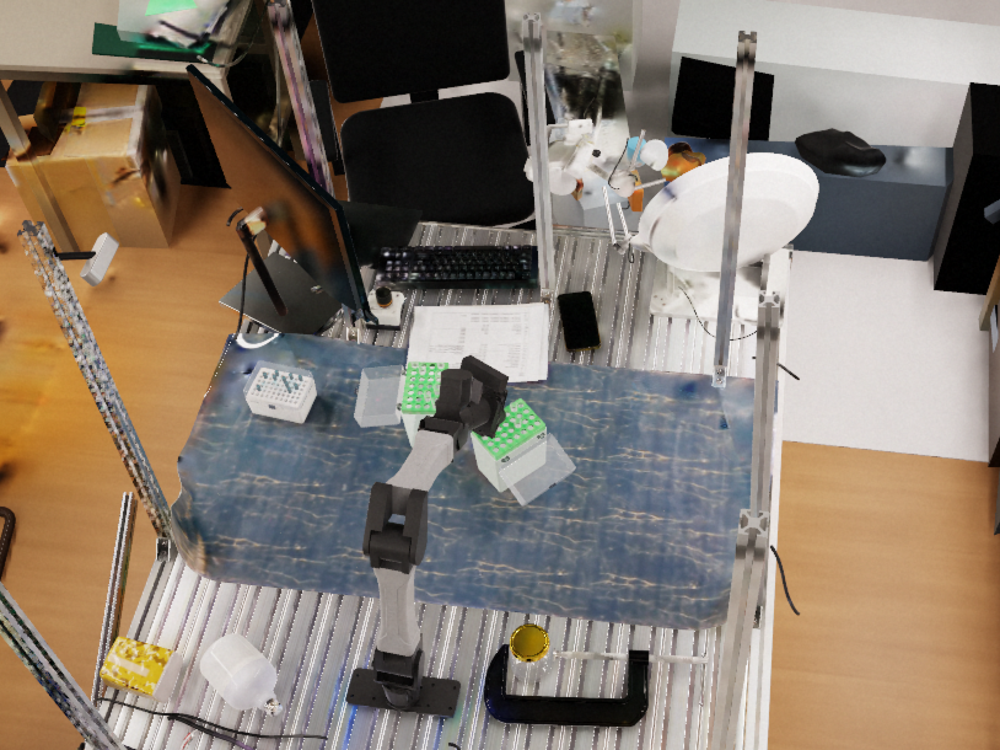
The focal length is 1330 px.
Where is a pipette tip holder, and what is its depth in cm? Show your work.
Pixel: (526, 476)
Edge pixels: (487, 478), (546, 434)
Apparent span = √((546 − 487)² + (478 − 434)²) = 74 px
Physical span ≈ 15.3 cm
Distance = focal length × physical span ÷ apparent span = 1330 × 15.3 ÷ 74 = 275.0 cm
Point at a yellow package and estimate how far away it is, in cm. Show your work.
Pixel: (145, 679)
Edge pixels: (105, 657), (176, 679)
Apparent span = √((176 − 105)² + (679 − 657)²) = 74 px
Physical span ≈ 13.1 cm
Distance = focal length × physical span ÷ apparent span = 1330 × 13.1 ÷ 74 = 235.4 cm
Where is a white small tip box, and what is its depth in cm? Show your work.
Pixel: (270, 391)
Edge pixels: (245, 384), (314, 399)
Apparent span = √((314 − 245)² + (399 − 384)²) = 71 px
Physical span ≈ 14.2 cm
Distance = focal length × physical span ÷ apparent span = 1330 × 14.2 ÷ 71 = 266.0 cm
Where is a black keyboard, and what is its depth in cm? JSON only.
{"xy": [392, 263], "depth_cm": 300.2}
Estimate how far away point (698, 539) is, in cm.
259.6
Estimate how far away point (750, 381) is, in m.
2.827
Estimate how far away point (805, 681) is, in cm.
321.2
